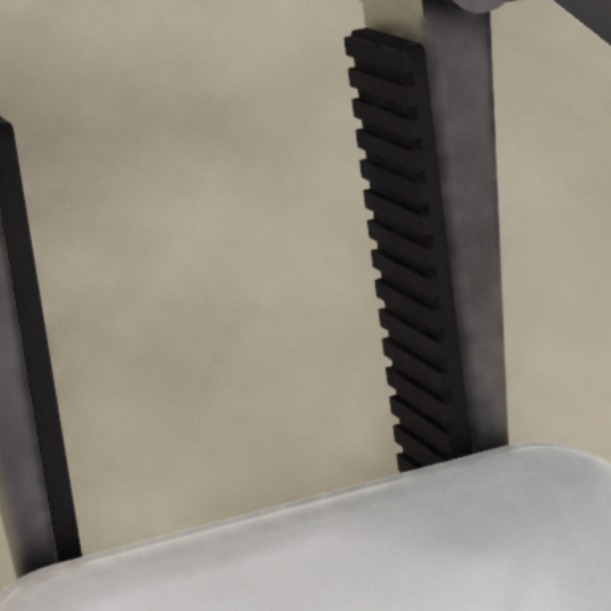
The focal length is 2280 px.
Looking at this photo, what's the depth of the point at (390, 305)?
A. 0.556 m
B. 1.002 m
C. 0.171 m
D. 0.309 m
D. 0.309 m
Looking at this photo, what's the depth of the point at (436, 471)?
A. 0.097 m
B. 0.287 m
C. 0.167 m
B. 0.287 m
Which is more close to camera, the point at (345, 552) or the point at (359, 469)?
A. the point at (345, 552)
B. the point at (359, 469)
A. the point at (345, 552)
